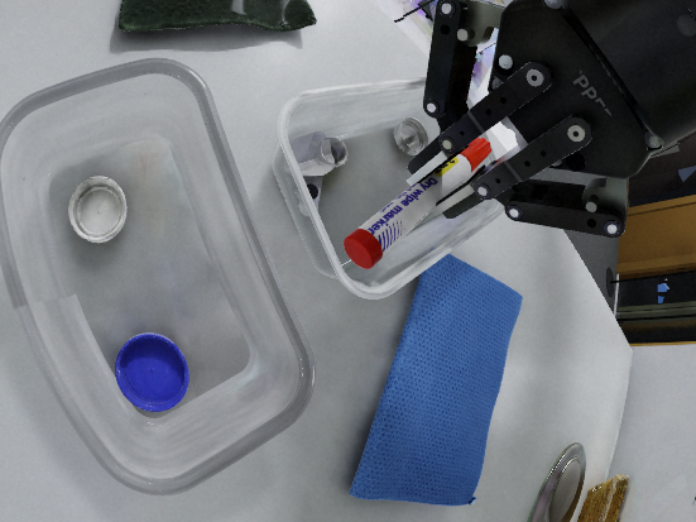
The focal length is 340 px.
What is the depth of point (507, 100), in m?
0.121
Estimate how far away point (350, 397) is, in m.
0.211
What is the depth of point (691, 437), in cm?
47.3
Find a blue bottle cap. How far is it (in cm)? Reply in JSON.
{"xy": [153, 378], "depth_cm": 13.3}
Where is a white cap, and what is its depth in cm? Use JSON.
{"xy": [94, 225], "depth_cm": 12.3}
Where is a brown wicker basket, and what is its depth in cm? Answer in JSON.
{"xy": [600, 516], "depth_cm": 42.1}
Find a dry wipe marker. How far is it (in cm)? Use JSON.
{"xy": [399, 220], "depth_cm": 16.7}
